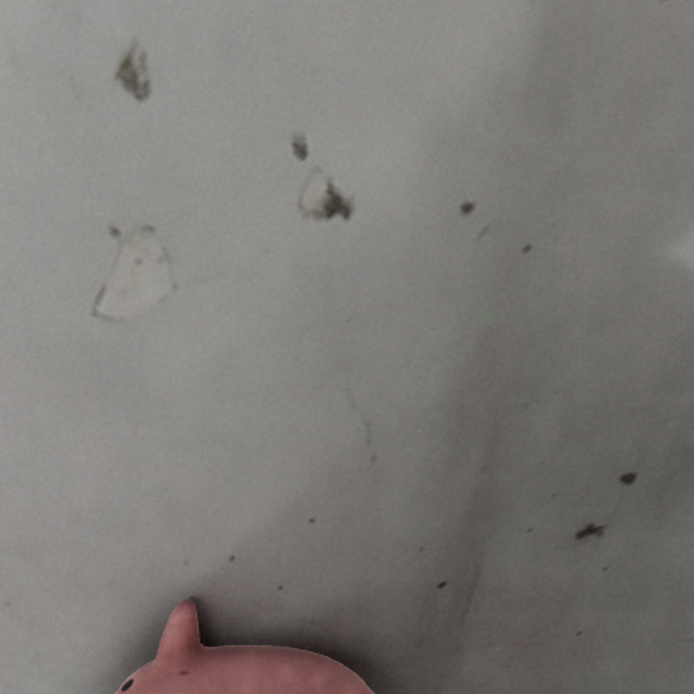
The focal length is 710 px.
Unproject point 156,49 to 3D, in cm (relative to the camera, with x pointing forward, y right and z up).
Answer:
(7.4, -2.0, 3.1)

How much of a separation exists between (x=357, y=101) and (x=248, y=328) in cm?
2.9

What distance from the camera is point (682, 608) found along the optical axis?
0.114 metres

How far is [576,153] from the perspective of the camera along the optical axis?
8.2 cm

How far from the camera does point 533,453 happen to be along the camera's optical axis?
3.92 inches

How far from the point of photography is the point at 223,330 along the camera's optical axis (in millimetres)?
89

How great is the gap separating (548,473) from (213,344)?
4.9 cm

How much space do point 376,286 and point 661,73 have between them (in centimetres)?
3.6

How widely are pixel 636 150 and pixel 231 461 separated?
0.062 m

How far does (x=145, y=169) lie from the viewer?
0.079 meters

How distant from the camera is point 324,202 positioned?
8.2 centimetres

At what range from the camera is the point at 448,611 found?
113mm

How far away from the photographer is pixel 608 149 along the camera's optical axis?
8.2cm

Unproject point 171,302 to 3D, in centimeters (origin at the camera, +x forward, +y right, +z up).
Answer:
(8.7, -2.2, 0.5)

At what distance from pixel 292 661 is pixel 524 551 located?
3.9cm

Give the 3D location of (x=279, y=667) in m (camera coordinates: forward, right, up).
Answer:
(0.106, -0.010, -0.049)

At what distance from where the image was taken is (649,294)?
90 mm

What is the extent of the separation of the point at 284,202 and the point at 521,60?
28mm
